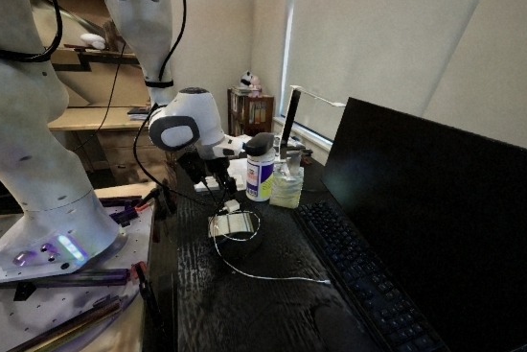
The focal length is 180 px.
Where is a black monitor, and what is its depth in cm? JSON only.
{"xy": [412, 211], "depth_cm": 36.7}
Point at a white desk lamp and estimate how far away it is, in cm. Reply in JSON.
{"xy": [294, 99], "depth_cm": 86.6}
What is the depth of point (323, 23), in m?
1.165
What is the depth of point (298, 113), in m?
1.554
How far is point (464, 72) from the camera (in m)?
0.567
